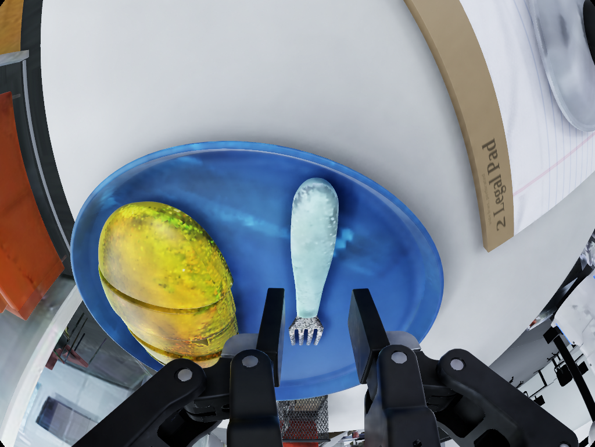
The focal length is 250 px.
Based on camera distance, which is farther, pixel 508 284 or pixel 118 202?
pixel 508 284

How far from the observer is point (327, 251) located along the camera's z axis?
0.380ft

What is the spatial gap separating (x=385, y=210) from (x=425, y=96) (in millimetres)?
56

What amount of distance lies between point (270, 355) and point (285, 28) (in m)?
0.12

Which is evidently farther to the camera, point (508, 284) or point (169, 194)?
point (508, 284)

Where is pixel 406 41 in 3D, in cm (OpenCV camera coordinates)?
(4.4, -7.4, 7.8)

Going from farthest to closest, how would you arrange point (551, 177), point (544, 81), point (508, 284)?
point (508, 284) → point (551, 177) → point (544, 81)

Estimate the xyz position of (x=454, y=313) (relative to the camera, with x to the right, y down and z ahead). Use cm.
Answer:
(13.0, 7.5, 17.4)

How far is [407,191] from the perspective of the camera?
0.12 m

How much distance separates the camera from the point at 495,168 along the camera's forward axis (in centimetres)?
9.9

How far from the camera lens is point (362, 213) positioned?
117 mm

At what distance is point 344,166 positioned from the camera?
0.282ft

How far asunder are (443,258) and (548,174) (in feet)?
0.30

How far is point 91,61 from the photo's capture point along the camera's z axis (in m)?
0.07

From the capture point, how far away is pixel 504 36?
64mm

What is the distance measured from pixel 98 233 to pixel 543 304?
1.418 ft

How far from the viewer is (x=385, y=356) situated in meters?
0.06
